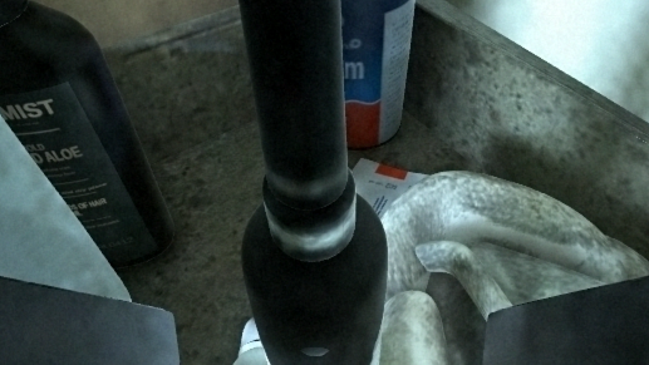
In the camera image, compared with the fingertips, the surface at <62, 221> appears higher.
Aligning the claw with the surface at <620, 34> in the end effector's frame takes 11.9cm to the right and 3.9cm up.
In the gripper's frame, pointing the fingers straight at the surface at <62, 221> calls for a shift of 8.9cm to the left and 1.4cm down.
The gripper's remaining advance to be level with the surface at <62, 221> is 6.9cm.
